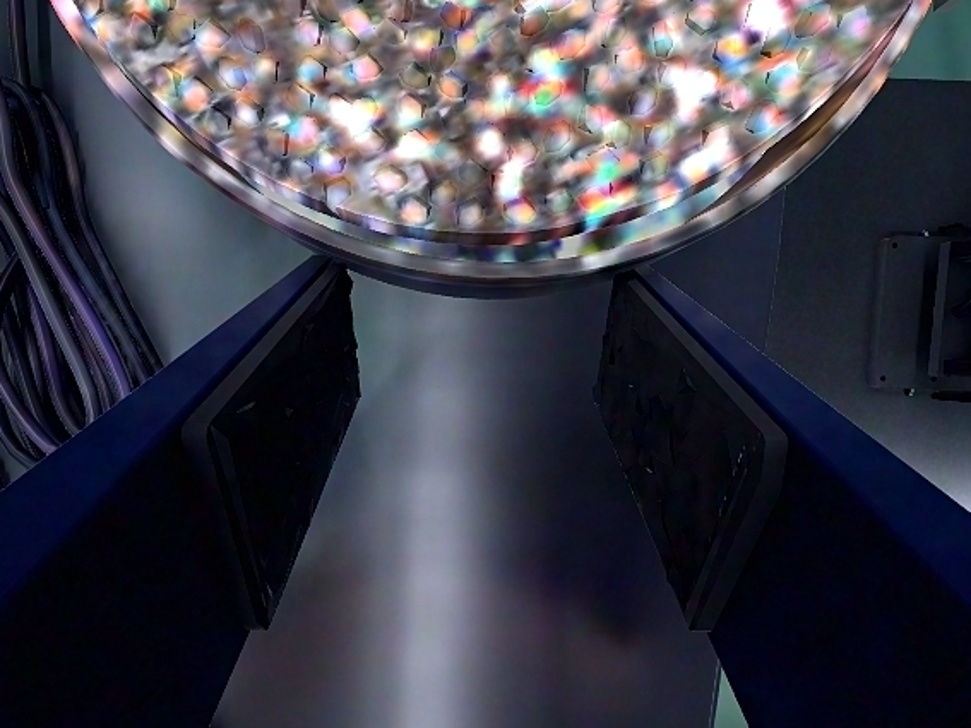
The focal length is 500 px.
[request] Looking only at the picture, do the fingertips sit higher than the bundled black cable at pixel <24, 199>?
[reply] nope
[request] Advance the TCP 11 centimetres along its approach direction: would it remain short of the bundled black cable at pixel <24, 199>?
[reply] nope
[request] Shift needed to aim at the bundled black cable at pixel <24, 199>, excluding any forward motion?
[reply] 11.8 centimetres to the left, then 1.5 centimetres up
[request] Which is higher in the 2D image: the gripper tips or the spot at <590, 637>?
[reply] the gripper tips
